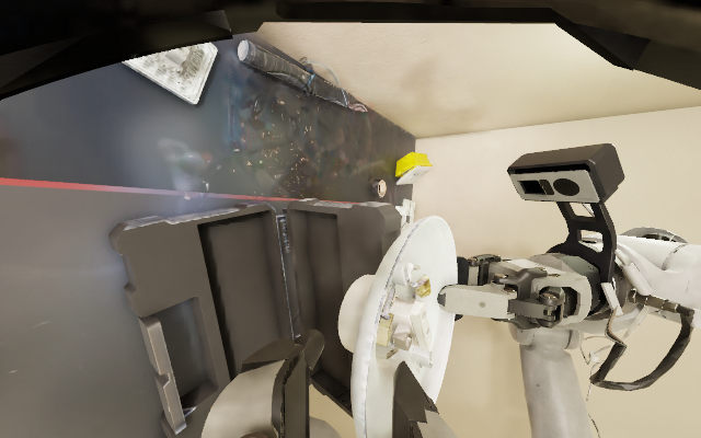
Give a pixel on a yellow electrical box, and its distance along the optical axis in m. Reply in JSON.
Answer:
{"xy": [417, 169], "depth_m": 0.689}

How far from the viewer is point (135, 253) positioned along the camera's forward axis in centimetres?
23.7

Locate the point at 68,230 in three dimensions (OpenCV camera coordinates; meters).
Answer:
(-0.251, 0.010, 0.222)

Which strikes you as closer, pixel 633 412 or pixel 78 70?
pixel 78 70

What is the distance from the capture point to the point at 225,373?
318mm

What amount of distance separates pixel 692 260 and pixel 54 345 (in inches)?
22.27

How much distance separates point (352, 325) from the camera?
151 millimetres

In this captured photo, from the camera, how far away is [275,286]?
1.282ft

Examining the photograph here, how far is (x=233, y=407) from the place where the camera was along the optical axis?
6.8cm

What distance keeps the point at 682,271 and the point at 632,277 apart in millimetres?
61

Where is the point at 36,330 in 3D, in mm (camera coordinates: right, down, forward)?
(-266, 94, 212)

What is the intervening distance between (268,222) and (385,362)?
0.261 metres

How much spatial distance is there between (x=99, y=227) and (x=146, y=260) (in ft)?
0.169

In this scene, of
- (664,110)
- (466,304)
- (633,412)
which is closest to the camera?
(466,304)

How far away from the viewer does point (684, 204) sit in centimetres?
51.9

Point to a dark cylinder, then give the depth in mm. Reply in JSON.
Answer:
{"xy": [272, 62], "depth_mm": 344}

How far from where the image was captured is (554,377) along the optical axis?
462 mm

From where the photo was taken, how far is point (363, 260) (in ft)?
0.907

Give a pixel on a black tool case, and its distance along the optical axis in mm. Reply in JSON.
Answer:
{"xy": [241, 255], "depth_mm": 352}

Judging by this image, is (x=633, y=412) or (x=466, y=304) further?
(x=633, y=412)
